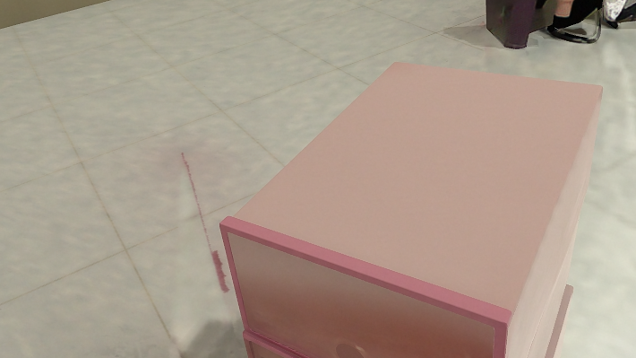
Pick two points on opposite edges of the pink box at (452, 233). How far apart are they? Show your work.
True size ≈ 25.4 cm
Endpoints: (240, 209), (568, 247)
Size in pixels = sqrt((568 - 240)^2 + (247 - 209)^2) = 330 px
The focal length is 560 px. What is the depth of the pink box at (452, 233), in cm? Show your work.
Depth = focal length * true size / size in pixels = 560 * 25.4 / 330 = 43.1 cm
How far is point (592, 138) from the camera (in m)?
0.50
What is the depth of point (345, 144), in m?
0.48
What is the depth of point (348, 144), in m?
0.48
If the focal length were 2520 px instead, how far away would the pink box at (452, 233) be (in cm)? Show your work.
Depth = focal length * true size / size in pixels = 2520 * 25.4 / 330 = 194.0 cm
